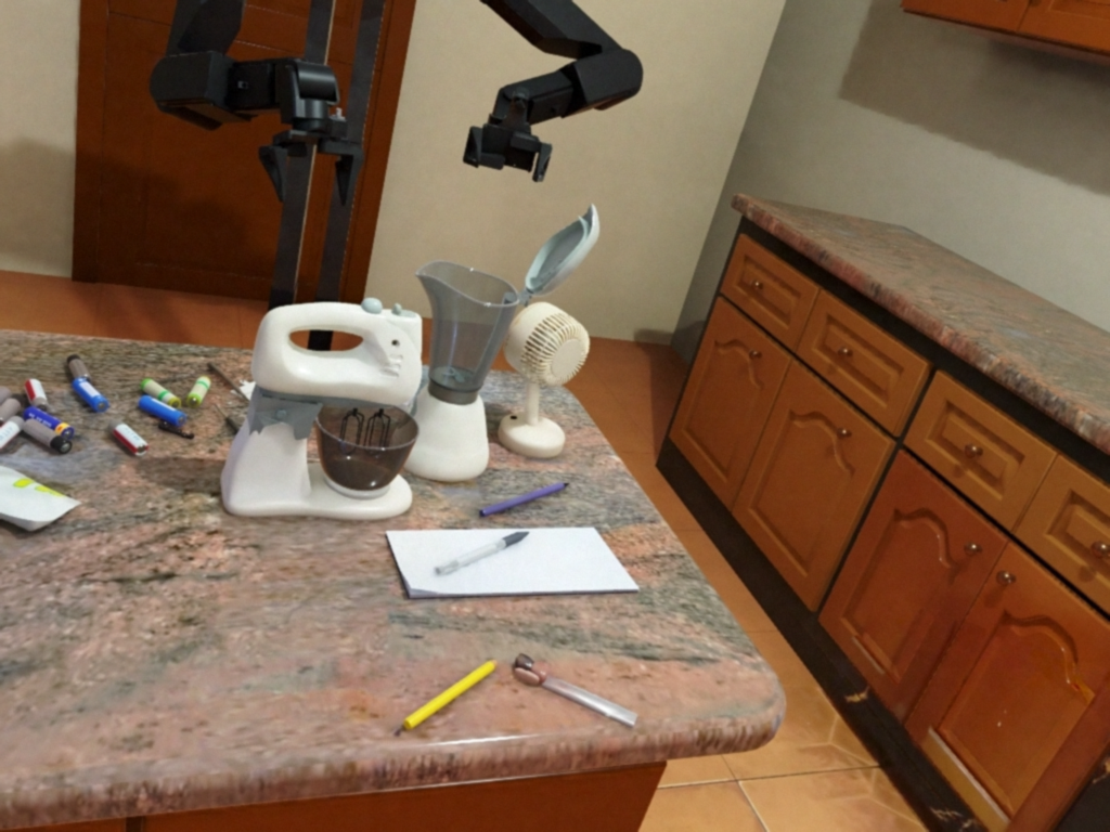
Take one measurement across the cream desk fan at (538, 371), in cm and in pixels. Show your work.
Real size: about 17.0 cm
Edge pixels: (517, 452), (556, 307)
Size in pixels = sqrt((556 - 517)^2 + (452 - 307)^2) = 150 px
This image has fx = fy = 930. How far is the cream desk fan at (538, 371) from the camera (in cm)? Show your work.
Distance = focal length * real size / size in pixels = 930 * 17.0 / 150 = 105.4 cm
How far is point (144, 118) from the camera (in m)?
3.04
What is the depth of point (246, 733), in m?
0.62
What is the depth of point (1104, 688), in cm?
157.3
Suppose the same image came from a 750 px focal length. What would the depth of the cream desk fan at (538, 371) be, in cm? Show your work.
Distance = focal length * real size / size in pixels = 750 * 17.0 / 150 = 85.0 cm
